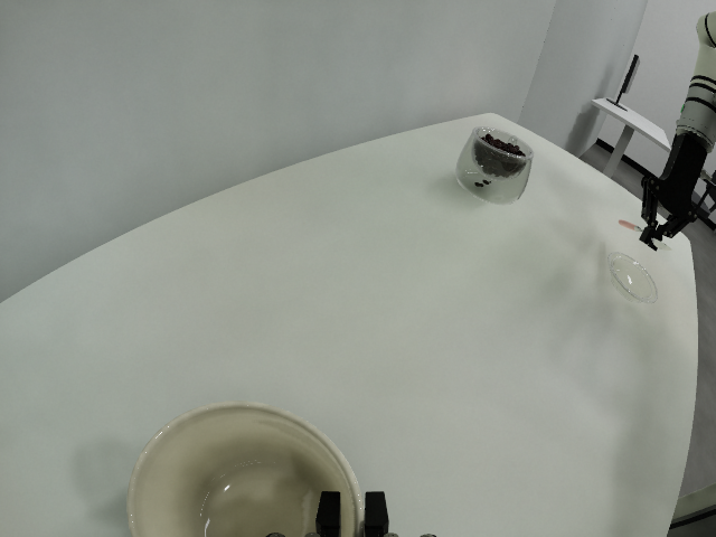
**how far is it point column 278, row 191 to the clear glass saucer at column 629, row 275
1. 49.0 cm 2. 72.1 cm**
1

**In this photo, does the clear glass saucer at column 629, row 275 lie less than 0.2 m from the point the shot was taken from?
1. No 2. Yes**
1

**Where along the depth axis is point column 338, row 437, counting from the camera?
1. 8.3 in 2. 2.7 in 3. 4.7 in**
1

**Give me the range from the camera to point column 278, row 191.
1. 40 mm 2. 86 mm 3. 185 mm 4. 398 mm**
4

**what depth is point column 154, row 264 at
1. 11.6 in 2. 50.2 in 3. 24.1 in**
1

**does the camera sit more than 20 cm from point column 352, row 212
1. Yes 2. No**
1

